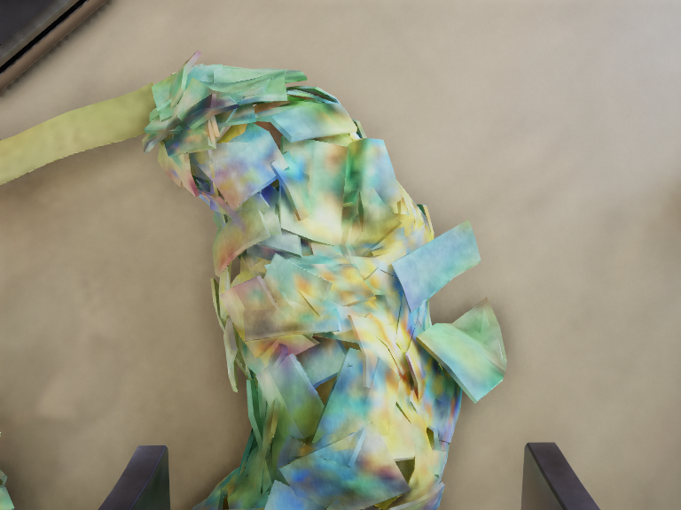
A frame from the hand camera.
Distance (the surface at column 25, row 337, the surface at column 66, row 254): 3.2 cm.
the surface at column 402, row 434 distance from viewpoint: 18.0 cm.
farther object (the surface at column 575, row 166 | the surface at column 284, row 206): The surface at column 575, row 166.
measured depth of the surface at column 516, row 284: 24.5 cm.
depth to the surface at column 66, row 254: 24.8 cm.
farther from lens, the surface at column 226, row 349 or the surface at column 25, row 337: The surface at column 25, row 337.
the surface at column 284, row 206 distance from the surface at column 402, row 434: 6.9 cm.
